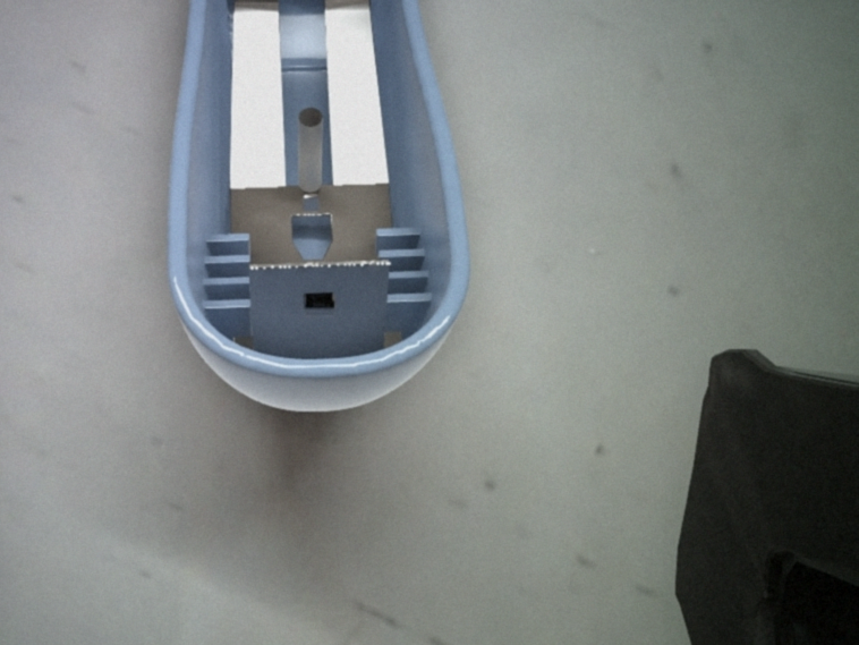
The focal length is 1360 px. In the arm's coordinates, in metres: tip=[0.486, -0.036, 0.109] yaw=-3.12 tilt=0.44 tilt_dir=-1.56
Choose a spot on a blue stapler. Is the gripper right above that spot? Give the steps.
Blue stapler: pixel (329, 212)
Where the gripper would land: (310, 453)
Error right in the picture ≈ 0.002 m
Error up in the picture ≈ 0.025 m
Picture right, in the arm's axes = (cos(yaw), sin(yaw)) = (cos(-3.12), sin(-3.12)) = (-1.000, -0.022)
Picture up, in the arm's axes = (-sin(yaw), cos(yaw)) = (0.022, -1.000)
Move = error right × picture right + error up × picture up = 0.002 × (-1.000, -0.022) + 0.025 × (0.022, -1.000) = (-0.001, -0.025) m
Goal = tip + move = (0.486, -0.036) + (-0.001, -0.025) = (0.485, -0.061) m
Distance to move = √((-0.001)² + (-0.025)²) = 0.025 m
Lined up (within 0.02 m)? 0.025 ≥ 0.02, so no
